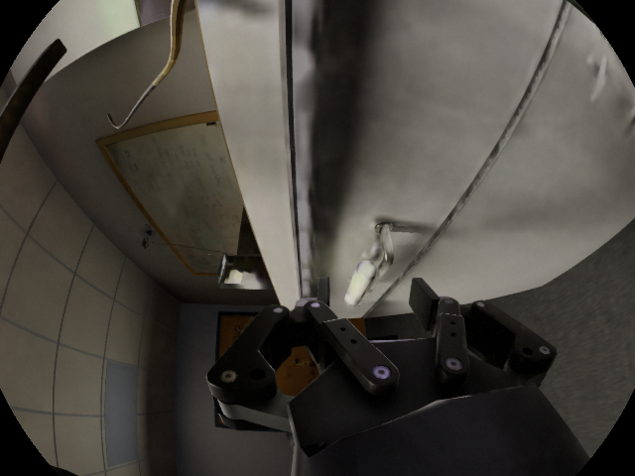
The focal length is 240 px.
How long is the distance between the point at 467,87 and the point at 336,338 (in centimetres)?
13.2

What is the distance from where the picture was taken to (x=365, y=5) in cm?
6.1

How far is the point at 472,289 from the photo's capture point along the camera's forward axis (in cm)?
40.9

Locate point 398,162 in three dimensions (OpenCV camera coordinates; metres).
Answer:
(0.049, -0.046, 0.136)

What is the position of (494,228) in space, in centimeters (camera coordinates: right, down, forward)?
(18.6, -1.0, 20.8)

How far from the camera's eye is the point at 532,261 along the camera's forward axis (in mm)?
317

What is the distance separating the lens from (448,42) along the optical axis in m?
0.070

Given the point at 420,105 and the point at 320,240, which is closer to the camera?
the point at 420,105

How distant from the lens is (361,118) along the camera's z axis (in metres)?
0.110

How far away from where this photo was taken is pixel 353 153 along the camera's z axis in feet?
0.426

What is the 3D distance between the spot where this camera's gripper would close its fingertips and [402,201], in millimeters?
68

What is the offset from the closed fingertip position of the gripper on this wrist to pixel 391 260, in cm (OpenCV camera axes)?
(2.1, -1.8, 1.7)

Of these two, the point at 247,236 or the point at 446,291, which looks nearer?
the point at 446,291

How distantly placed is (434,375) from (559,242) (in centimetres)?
41.2

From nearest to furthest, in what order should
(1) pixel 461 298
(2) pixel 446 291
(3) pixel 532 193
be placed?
1. (3) pixel 532 193
2. (2) pixel 446 291
3. (1) pixel 461 298

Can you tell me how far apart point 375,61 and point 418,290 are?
0.434 ft

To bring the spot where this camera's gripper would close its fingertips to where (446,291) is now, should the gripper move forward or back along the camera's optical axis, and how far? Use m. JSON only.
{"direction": "forward", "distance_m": 0.226}

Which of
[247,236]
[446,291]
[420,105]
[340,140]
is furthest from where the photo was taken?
[247,236]

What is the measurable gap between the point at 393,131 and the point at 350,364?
4.42 inches

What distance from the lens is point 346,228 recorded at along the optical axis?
197 millimetres

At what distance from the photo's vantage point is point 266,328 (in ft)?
0.313

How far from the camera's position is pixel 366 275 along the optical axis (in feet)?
0.652

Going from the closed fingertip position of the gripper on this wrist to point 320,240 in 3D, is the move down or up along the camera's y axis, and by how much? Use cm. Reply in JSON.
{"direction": "up", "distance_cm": 3.4}

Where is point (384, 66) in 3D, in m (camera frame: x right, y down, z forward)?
(0.029, -0.075, 0.085)

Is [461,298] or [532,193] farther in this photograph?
[461,298]

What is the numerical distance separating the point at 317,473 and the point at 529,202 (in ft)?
0.851

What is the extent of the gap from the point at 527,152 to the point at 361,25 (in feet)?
0.466
